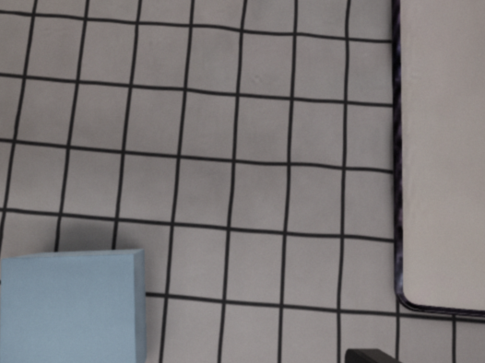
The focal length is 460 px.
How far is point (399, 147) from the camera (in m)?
0.316
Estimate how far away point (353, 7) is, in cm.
33.6
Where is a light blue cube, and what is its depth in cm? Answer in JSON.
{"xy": [84, 298], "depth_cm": 23.8}
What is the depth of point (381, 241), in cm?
31.2
